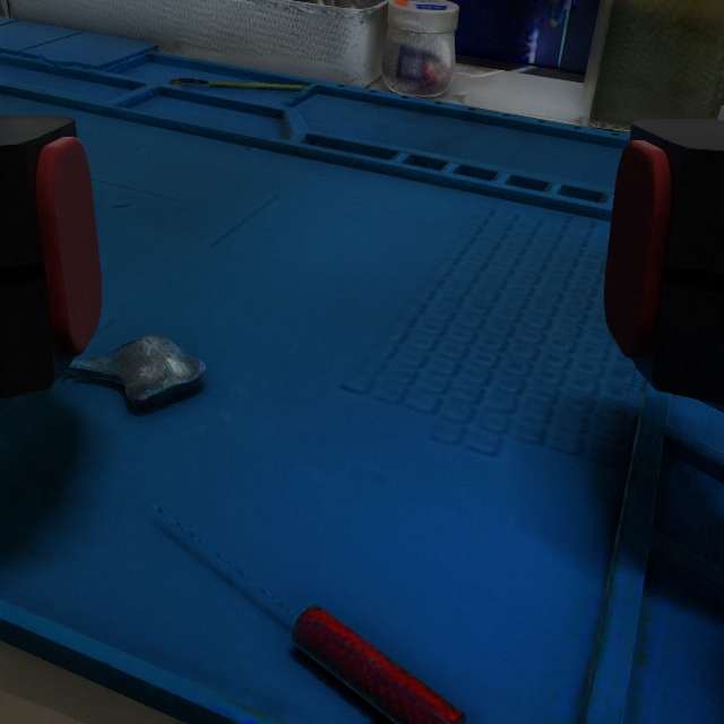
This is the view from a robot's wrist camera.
Operator: Which object has the greater depth, the small red screwdriver at pixel [311, 627] or the small crumpled scrap at pixel [145, 365]?
Robot: the small crumpled scrap
Operator: For this image, determine the depth of the spot at pixel [554, 465].
Robot: 7.3 inches
Operator: Camera distance of the spot at pixel [220, 199]?
Robot: 11.5 inches
Operator: Pick the nearer of the spot at pixel [433, 246] and the small jar at pixel [432, 66].
Robot: the spot at pixel [433, 246]
